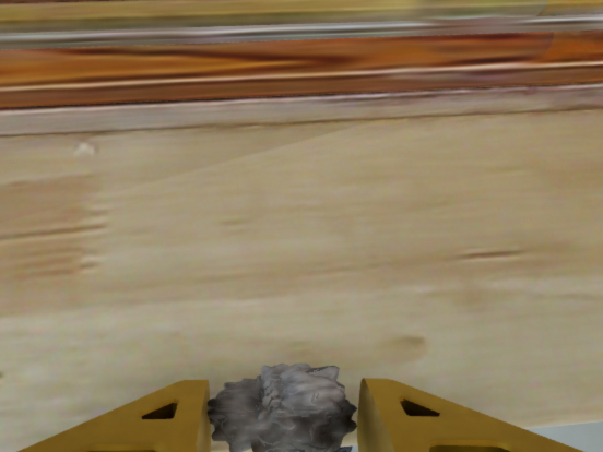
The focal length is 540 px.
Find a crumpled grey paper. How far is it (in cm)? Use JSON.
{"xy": [291, 428], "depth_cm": 8.0}
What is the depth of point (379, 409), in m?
0.076
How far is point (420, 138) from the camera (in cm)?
15.7
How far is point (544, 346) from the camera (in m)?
0.132
